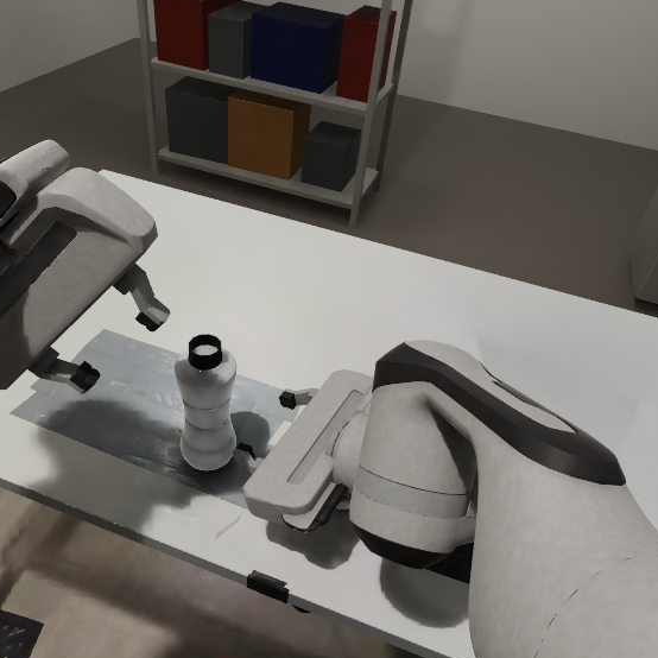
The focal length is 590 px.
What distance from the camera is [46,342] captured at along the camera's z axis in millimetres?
442

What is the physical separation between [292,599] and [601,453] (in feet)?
1.362

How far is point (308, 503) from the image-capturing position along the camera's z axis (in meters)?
0.565

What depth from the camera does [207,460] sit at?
0.690 meters

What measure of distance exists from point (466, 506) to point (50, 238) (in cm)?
37.1

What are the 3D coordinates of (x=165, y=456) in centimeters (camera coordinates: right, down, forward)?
(-19.8, 15.5, 72.1)

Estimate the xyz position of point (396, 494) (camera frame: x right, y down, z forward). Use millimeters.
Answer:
(52, 127, 459)

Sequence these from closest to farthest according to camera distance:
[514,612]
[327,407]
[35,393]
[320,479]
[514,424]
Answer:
[514,612], [514,424], [320,479], [327,407], [35,393]

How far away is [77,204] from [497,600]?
1.075 ft

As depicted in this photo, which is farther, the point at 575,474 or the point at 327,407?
the point at 327,407

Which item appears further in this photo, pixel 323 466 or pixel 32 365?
pixel 323 466

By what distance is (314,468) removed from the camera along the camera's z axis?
0.594 meters

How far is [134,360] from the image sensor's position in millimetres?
836

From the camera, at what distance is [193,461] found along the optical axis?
69.4 cm

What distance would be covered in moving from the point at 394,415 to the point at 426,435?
29mm

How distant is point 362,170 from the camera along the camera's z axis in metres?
2.454

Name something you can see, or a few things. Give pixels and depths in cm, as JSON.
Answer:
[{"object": "white bottle", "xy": [216, 377], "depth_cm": 61.7}]

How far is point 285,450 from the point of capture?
62.0 centimetres
